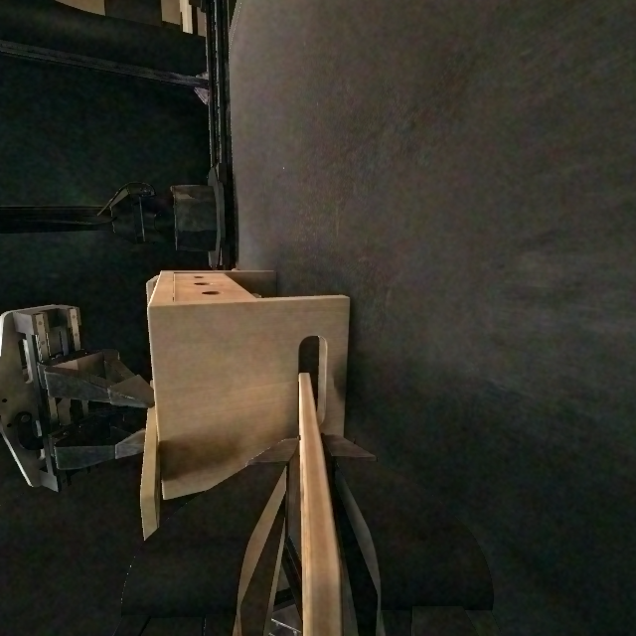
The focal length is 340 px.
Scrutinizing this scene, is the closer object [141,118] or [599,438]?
[599,438]

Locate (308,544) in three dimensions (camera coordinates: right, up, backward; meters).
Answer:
(-0.002, -0.045, -0.069)

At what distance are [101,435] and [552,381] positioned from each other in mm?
326

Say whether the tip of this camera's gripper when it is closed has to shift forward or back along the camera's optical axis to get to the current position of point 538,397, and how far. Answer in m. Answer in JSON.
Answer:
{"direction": "back", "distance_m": 0.020}

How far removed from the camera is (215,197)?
0.660 meters

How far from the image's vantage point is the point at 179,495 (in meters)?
0.220

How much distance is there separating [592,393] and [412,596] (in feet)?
0.271

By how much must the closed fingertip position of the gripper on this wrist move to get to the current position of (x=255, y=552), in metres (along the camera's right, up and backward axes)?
(-0.010, 0.001, 0.067)

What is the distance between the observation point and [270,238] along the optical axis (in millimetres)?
431

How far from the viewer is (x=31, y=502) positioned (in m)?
0.518

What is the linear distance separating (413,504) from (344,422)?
0.185 m

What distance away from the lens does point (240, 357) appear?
8.48 inches

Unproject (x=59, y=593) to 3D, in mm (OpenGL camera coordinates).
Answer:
(-281, -299, -373)

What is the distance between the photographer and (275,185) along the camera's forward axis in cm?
39.8

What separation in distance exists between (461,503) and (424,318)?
85mm

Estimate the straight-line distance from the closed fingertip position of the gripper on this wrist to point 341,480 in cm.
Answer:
4.2

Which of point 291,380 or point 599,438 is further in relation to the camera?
point 291,380

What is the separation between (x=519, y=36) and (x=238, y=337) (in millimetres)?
186

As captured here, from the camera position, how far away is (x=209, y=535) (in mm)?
67

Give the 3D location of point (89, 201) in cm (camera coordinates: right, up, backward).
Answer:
(-52.1, 26.7, -78.5)

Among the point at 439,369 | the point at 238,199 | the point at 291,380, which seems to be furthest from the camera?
the point at 238,199

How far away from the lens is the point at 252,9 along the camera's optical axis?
0.452 m

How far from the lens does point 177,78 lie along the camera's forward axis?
29.87 inches

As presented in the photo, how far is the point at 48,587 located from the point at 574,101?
591mm

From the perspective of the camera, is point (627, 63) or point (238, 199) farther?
point (238, 199)

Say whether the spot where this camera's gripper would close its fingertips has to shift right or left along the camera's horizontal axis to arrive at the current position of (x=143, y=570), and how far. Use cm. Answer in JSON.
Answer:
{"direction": "left", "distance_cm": 2.8}

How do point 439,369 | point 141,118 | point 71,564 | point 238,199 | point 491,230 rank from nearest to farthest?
point 491,230 → point 439,369 → point 71,564 → point 238,199 → point 141,118
